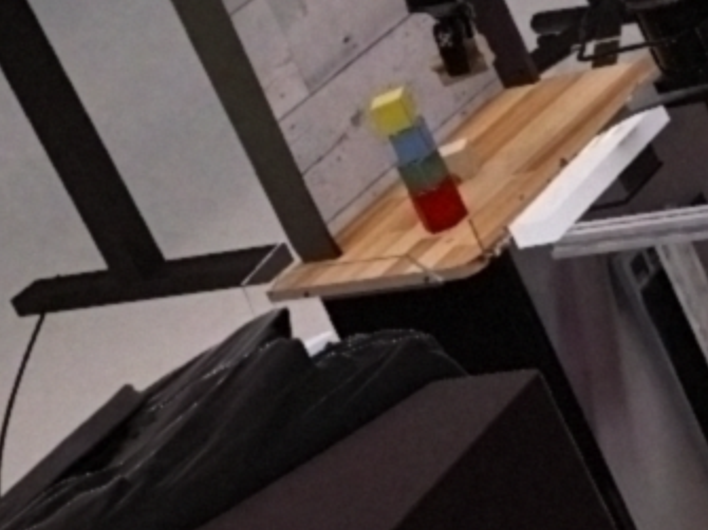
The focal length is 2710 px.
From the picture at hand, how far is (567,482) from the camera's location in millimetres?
2047

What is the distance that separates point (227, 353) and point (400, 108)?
0.271 meters

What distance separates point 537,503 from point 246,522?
0.719ft

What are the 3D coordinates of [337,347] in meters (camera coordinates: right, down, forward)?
(-0.014, 0.066, 2.183)

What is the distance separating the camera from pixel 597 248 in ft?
7.039

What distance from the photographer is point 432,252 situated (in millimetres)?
2348

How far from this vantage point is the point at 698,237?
6.803 ft

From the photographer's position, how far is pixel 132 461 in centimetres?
216.7

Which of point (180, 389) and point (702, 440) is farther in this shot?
point (702, 440)

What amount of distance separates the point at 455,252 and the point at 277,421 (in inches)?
11.50

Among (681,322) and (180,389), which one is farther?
(681,322)

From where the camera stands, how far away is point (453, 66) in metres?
2.411

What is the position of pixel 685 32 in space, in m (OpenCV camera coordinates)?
(0.270, -0.190, 2.201)

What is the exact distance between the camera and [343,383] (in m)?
2.125

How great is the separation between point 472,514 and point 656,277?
0.549 m

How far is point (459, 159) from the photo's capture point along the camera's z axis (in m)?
2.476

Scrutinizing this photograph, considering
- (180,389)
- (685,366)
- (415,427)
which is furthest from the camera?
(685,366)

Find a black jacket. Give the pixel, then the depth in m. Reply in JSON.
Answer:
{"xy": [157, 440], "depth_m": 2.166}

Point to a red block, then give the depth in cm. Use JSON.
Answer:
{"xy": [451, 210], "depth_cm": 237.7}
